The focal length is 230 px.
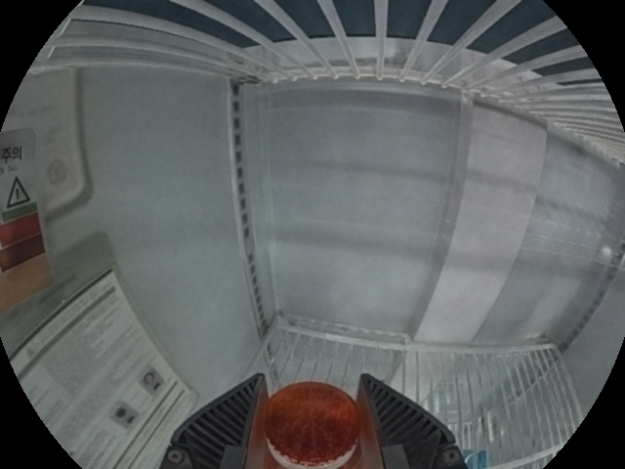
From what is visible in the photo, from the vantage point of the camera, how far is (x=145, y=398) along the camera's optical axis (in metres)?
0.093

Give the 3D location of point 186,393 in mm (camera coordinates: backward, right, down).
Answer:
(-132, -103, 129)

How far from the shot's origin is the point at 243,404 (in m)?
0.061

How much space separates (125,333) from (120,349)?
0.010m

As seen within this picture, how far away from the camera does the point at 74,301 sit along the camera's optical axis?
0.193 ft

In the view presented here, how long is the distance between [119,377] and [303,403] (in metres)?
0.109

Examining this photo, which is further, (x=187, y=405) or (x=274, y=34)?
(x=187, y=405)

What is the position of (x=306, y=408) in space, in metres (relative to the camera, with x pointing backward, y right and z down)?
(-0.067, -0.002, 0.065)

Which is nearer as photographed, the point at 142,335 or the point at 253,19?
the point at 253,19

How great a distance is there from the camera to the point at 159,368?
0.110m

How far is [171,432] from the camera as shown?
106mm

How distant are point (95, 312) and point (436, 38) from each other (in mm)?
209

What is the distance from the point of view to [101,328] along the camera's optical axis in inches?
2.84

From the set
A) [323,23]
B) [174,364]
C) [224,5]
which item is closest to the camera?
[224,5]

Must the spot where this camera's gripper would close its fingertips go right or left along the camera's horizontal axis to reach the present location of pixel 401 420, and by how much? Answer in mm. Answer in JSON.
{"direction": "right", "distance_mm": 29}

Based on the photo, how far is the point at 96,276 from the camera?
0.072 metres

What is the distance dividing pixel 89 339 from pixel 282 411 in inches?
3.94

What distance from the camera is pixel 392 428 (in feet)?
0.164

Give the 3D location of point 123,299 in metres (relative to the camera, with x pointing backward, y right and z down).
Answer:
(-0.089, -0.102, 0.035)

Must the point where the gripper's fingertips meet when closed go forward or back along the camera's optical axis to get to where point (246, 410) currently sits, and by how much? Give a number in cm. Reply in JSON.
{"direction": "back", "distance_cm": 2.2}

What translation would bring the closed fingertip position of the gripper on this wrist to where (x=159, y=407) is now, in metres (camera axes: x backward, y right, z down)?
(-0.021, -0.110, 0.056)

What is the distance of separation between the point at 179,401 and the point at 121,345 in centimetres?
8.0

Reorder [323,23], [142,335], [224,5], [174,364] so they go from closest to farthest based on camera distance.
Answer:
[224,5] < [323,23] < [142,335] < [174,364]

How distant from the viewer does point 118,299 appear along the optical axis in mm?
85

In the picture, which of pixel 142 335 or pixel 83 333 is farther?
pixel 142 335

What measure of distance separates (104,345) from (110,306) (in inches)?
0.89

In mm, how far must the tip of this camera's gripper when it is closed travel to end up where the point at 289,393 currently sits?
13
